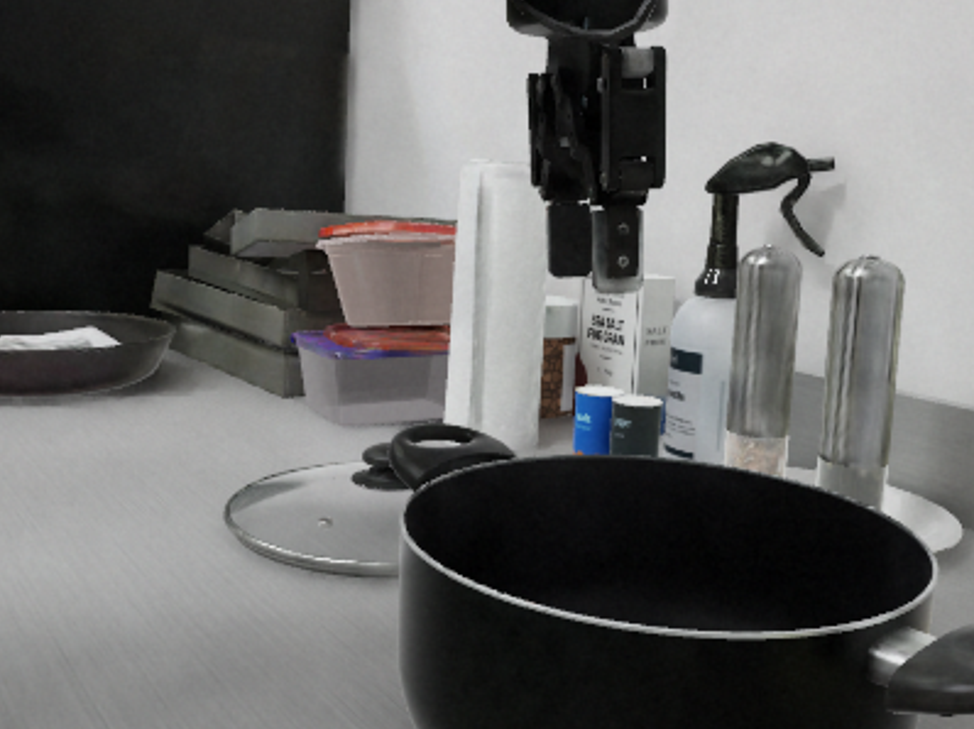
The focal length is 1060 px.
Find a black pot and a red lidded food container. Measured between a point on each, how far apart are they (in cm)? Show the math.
Black pot: pixel (725, 649), depth ≈ 37.6 cm
Red lidded food container: pixel (417, 265), depth ≈ 109.8 cm
Difference across the image ≈ 23.1 cm
Depth difference = 109.8 − 37.6 = 72.2 cm
Total distance = √(difference across the image² + depth difference²) = √(23.1² + 72.2²) = 75.8 cm
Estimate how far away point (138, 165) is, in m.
1.51
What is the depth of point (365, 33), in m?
1.67
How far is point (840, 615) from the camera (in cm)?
55.3
